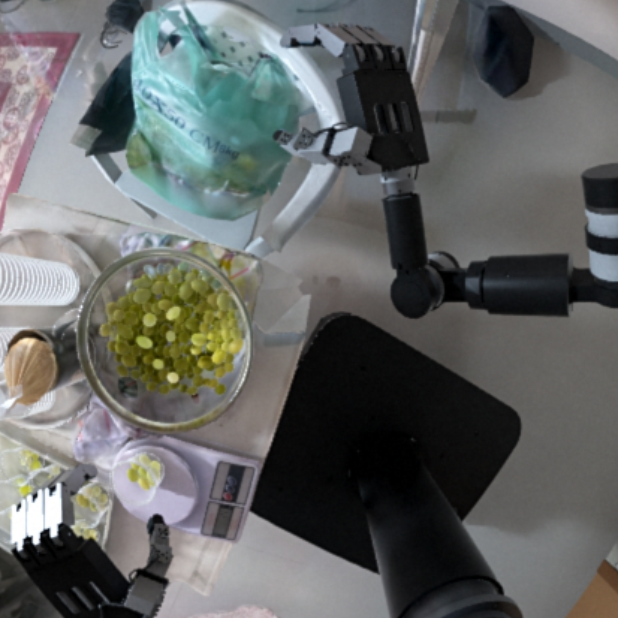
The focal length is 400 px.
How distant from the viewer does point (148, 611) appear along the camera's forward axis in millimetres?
328

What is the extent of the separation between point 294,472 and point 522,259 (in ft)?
2.435

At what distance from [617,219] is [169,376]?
59.9 centimetres

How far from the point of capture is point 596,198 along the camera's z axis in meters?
0.324

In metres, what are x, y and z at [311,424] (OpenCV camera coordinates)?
(0.015, 0.275, 0.947)

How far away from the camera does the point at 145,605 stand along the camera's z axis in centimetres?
32.8

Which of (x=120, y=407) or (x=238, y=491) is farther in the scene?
(x=238, y=491)

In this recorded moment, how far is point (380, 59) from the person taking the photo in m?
0.416

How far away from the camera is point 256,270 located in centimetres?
60.2

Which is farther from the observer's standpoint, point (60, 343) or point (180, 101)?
point (180, 101)

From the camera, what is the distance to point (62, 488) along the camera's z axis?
0.375 m

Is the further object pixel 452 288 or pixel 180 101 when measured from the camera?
pixel 180 101

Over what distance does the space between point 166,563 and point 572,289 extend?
54.7 cm

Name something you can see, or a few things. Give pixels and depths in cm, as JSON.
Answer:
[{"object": "green plastic bag", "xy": [192, 117], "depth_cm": 60.5}]

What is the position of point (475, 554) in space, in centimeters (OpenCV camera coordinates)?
(25.3, 34.3, 47.5)

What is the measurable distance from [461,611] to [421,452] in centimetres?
59.1

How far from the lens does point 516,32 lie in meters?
1.214

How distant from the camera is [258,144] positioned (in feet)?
2.252
